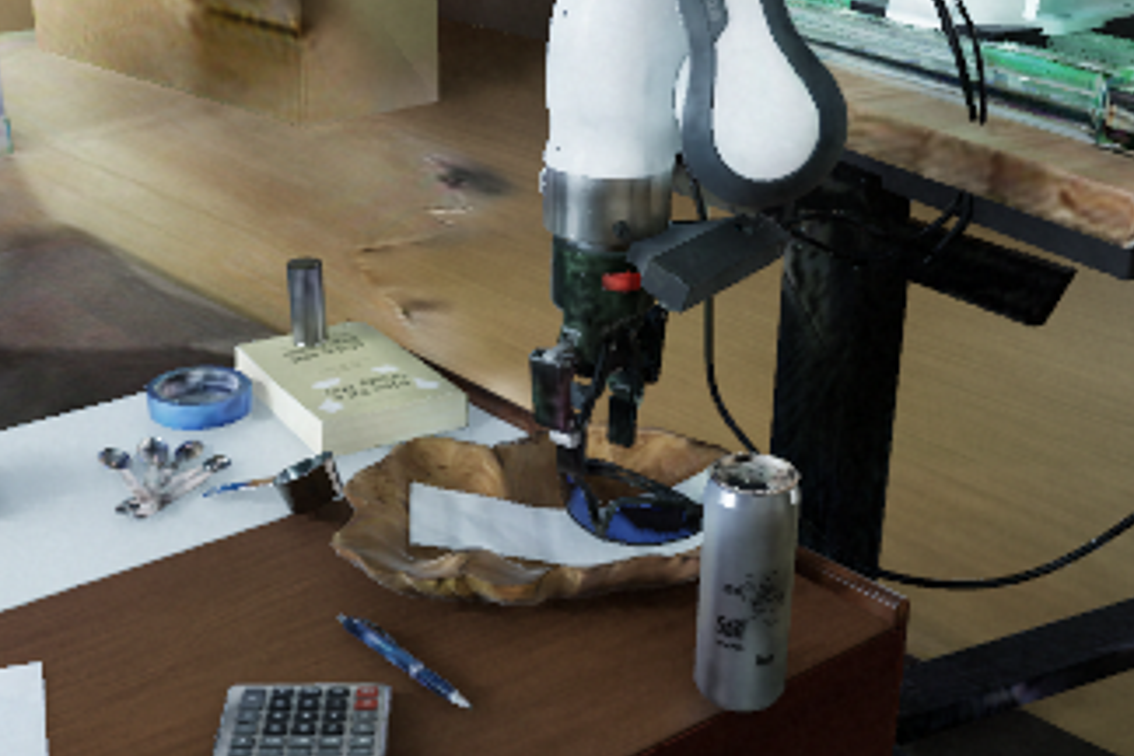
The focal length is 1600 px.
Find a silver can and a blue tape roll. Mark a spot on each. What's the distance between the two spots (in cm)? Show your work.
Silver can: at (729, 586), depth ≈ 95.8 cm
Blue tape roll: at (166, 390), depth ≈ 145.1 cm
Difference in the image plane ≈ 44.1 cm
Depth difference = 145.1 - 95.8 = 49.3 cm
Distance = sqrt(difference in the image plane^2 + depth difference^2) = sqrt(44.1^2 + 49.3^2) = 66.1 cm
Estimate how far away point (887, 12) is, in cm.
127.9
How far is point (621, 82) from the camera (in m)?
1.02
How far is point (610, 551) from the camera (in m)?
1.17
